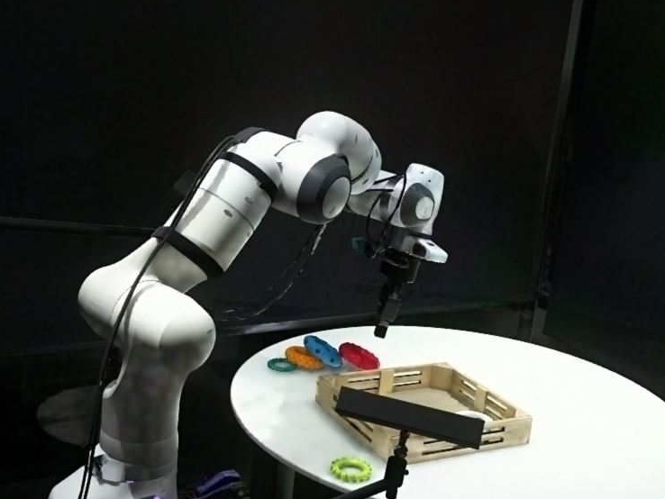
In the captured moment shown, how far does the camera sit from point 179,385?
130.6 cm

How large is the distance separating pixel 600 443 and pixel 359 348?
54.2cm

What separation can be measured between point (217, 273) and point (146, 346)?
164 mm

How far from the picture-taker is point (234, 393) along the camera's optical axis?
1.804 metres

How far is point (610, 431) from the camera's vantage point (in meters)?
1.782

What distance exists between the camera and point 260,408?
68.71 inches

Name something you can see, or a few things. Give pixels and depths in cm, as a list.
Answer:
- orange ring [302,356]: 194.0 cm
- light green ring [341,474]: 150.0 cm
- red ring [355,358]: 193.5 cm

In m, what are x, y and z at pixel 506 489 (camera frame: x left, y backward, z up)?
(-0.286, -1.520, -0.394)

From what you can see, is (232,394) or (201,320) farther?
(232,394)

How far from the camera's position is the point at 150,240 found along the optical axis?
4.343 feet

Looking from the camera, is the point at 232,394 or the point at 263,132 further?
the point at 232,394

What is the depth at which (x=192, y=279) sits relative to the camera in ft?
4.457

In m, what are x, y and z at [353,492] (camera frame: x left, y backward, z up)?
(-0.025, -1.095, -0.287)

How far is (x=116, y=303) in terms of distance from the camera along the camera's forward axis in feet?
4.193

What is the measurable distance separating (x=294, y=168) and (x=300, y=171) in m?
0.012

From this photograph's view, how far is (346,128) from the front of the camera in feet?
4.874

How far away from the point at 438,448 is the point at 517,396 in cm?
37.8

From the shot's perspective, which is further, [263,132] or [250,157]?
[263,132]
